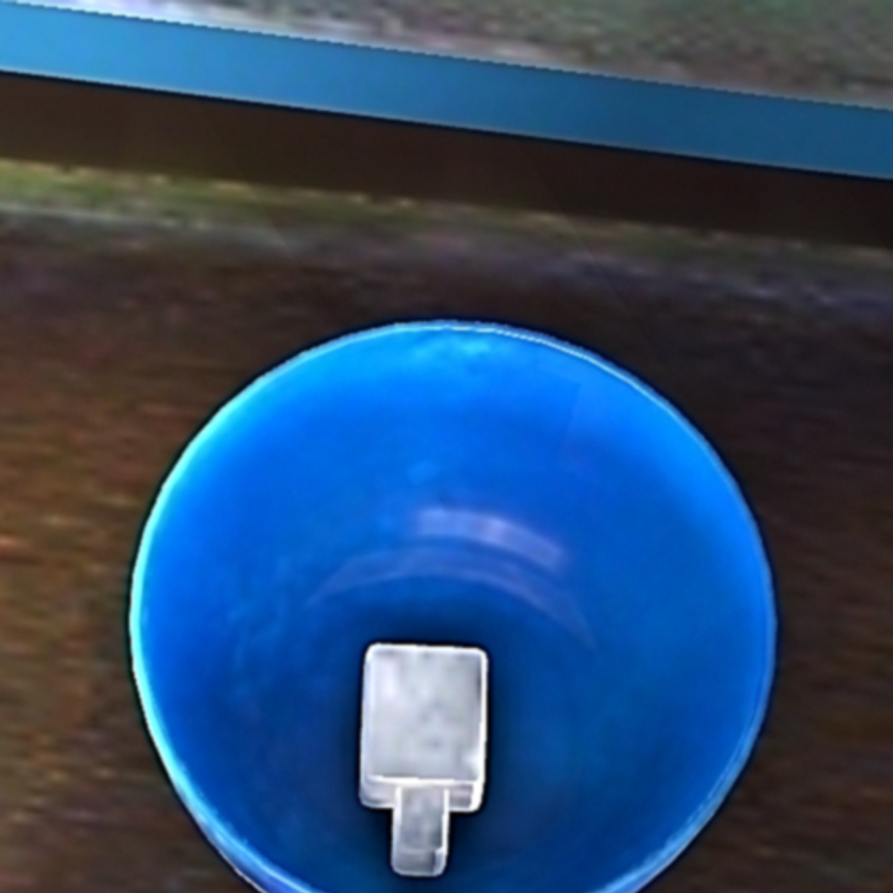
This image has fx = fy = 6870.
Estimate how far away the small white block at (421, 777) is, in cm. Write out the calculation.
Real size: about 3.3 cm
Edge pixels: (418, 875), (426, 646)
Size in pixels = sqrt((426 - 418)^2 + (875 - 646)^2) = 229 px
Distance from the camera = focal length * real size / size in pixels = 6870 * 3.3 / 229 = 99.0 cm
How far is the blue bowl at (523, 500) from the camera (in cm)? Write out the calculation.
Real size: about 8.8 cm
Edge pixels: (223, 406), (675, 857)
Size in pixels = sqrt((675 - 223)^2 + (857 - 406)^2) = 639 px
Distance from the camera = focal length * real size / size in pixels = 6870 * 8.8 / 639 = 94.6 cm
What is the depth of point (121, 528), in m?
0.994
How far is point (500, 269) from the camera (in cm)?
100.6
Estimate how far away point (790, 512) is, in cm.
99.4
